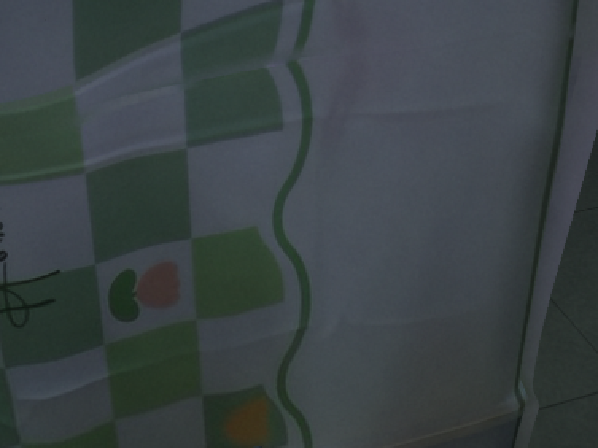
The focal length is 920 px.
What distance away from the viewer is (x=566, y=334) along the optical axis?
222.8cm

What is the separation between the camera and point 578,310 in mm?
2297

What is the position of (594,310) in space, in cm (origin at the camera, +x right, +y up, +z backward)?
(73.1, -21.5, -230.0)

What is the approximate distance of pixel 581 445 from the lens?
6.426 ft

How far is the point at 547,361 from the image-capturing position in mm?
2153

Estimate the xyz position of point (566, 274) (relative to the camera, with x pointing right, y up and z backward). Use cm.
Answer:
(69.5, -13.0, -240.8)

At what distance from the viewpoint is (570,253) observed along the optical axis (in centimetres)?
247.7

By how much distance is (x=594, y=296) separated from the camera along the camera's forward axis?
92.22 inches

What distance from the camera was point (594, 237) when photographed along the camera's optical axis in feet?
8.321

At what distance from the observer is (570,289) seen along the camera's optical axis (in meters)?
2.358

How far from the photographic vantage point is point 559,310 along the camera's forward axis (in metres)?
2.294

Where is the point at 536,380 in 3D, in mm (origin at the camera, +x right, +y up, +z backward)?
(540, -356, -2103)
